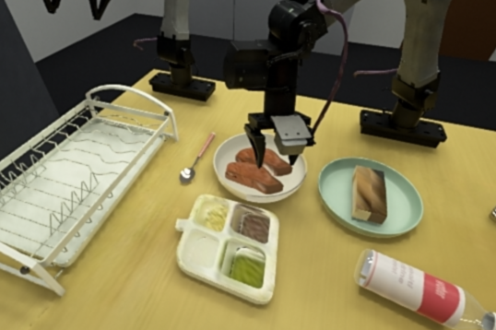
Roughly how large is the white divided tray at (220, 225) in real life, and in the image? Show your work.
True size ≈ 16.8 cm
Opposite edges: (181, 235), (276, 261)
Apparent size = sqrt((276 - 181)^2 + (261 - 235)^2) = 98 px
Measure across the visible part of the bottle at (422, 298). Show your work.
True size ≈ 5.8 cm
Opposite edges: (416, 312), (433, 276)
Apparent size = sqrt((433 - 416)^2 + (312 - 276)^2) = 40 px
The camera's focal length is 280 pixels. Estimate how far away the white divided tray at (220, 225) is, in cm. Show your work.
Depth = focal length * true size / apparent size = 280 * 16.8 / 98 = 48.0 cm
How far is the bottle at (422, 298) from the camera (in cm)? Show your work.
Depth = focal length * true size / apparent size = 280 * 5.8 / 40 = 40.6 cm
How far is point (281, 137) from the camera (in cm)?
44.0
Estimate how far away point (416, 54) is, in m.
0.55
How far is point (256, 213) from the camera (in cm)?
54.4
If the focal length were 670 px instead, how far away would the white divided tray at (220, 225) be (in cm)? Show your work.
Depth = focal length * true size / apparent size = 670 * 16.8 / 98 = 114.9 cm
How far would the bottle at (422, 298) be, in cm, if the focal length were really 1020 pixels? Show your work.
Depth = focal length * true size / apparent size = 1020 * 5.8 / 40 = 147.9 cm
